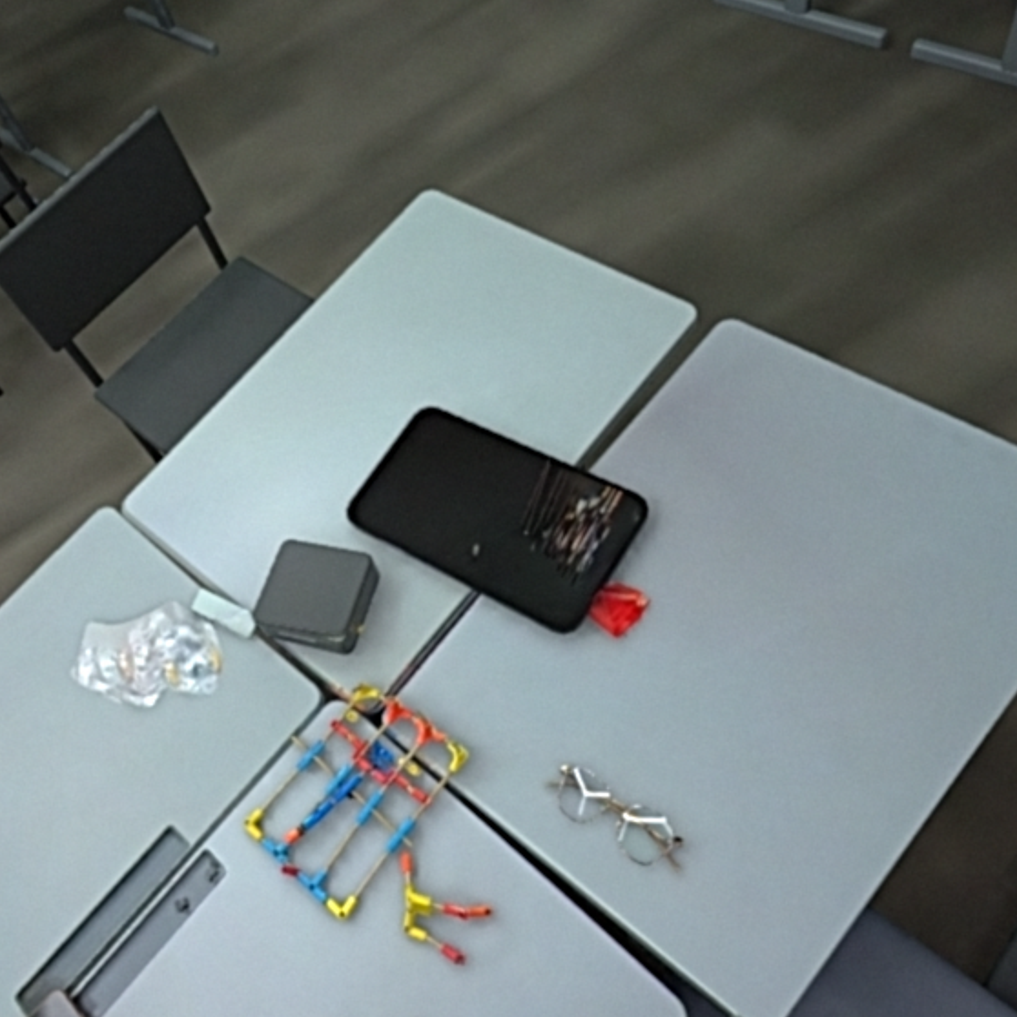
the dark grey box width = 13 cm
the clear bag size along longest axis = 21 cm
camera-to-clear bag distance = 133 cm
